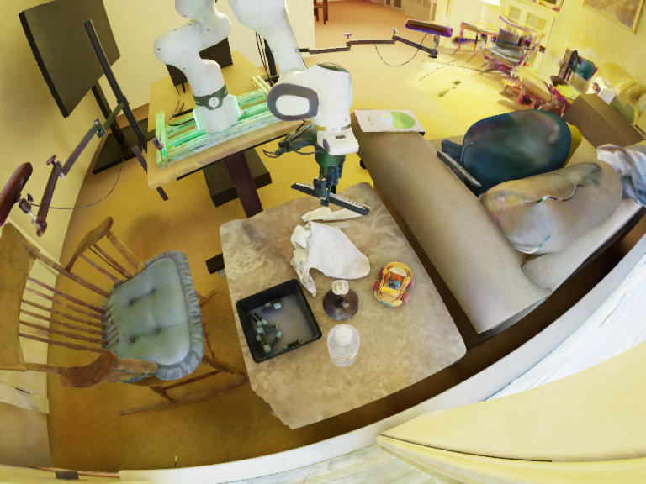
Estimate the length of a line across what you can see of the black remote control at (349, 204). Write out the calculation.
Actual span ≈ 10.7 cm
Opposite edges: (329, 197), (369, 212)
Apparent span = √((369 − 329)² + (212 − 197)²) = 43 px
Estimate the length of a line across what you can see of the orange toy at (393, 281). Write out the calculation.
Actual span ≈ 11.3 cm
Opposite edges: (385, 304), (401, 263)
Apparent span = √((401 − 385)² + (304 − 263)²) = 44 px
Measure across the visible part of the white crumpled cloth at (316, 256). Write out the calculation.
Actual span ≈ 17.4 cm
Opposite edges: (292, 266), (351, 242)
Apparent span = √((351 − 292)² + (266 − 242)²) = 64 px
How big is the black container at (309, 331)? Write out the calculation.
Actual span ≈ 17.2 cm
Opposite edges: (243, 334), (310, 307)
Apparent span = √((310 − 243)² + (334 − 307)²) = 72 px
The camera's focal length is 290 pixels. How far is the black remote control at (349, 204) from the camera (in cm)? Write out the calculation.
Distance from the camera = focal length × actual span ÷ apparent span = 290 × 10.7 ÷ 43 = 72.2 cm
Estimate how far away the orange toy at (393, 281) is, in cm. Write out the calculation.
Distance from the camera = focal length × actual span ÷ apparent span = 290 × 11.3 ÷ 44 = 74.5 cm
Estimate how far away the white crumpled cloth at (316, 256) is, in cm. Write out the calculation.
Distance from the camera = focal length × actual span ÷ apparent span = 290 × 17.4 ÷ 64 = 78.8 cm
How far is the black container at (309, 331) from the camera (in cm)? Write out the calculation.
Distance from the camera = focal length × actual span ÷ apparent span = 290 × 17.2 ÷ 72 = 69.3 cm
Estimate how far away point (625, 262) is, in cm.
77.5
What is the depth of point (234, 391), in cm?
111.4
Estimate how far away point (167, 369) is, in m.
0.74
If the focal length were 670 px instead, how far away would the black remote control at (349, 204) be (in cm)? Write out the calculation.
Distance from the camera = focal length × actual span ÷ apparent span = 670 × 10.7 ÷ 43 = 166.7 cm
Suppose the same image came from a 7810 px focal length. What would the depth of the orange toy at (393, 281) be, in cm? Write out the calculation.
Distance from the camera = focal length × actual span ÷ apparent span = 7810 × 11.3 ÷ 44 = 2005.8 cm
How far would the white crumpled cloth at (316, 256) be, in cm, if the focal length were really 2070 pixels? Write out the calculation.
Distance from the camera = focal length × actual span ÷ apparent span = 2070 × 17.4 ÷ 64 = 562.8 cm
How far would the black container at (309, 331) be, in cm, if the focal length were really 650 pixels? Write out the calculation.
Distance from the camera = focal length × actual span ÷ apparent span = 650 × 17.2 ÷ 72 = 155.3 cm
